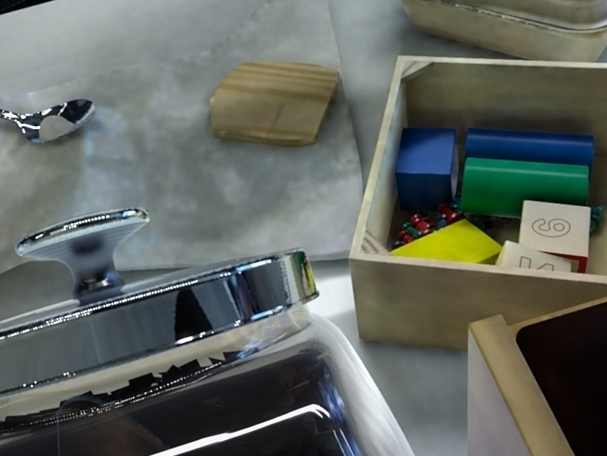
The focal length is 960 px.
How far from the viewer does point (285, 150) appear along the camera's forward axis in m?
0.534

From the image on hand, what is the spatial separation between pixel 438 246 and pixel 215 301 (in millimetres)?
230

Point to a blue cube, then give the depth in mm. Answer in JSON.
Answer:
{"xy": [427, 161], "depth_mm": 477}

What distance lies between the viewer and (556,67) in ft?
1.529

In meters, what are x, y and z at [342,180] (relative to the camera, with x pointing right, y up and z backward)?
(0.020, 0.025, -0.506)

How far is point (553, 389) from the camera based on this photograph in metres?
0.209

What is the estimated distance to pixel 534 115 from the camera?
0.493 meters

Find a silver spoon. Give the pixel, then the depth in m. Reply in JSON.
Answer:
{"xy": [80, 116], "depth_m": 0.564}

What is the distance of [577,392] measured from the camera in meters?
0.208

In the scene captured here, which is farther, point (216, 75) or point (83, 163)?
point (216, 75)

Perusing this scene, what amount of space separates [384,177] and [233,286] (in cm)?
22.1

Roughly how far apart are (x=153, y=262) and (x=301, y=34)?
0.633 ft

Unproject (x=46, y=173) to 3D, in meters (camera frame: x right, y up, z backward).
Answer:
(-0.146, 0.031, -0.537)

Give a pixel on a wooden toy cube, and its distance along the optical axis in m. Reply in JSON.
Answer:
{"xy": [556, 230], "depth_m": 0.439}

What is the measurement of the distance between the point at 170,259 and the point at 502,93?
7.36 inches

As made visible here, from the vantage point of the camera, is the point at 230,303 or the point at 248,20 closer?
the point at 230,303

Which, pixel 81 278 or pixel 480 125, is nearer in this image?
pixel 81 278

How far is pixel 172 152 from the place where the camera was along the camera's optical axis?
54.4cm

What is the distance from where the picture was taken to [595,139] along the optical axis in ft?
1.634

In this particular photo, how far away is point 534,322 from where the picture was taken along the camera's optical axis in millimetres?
220
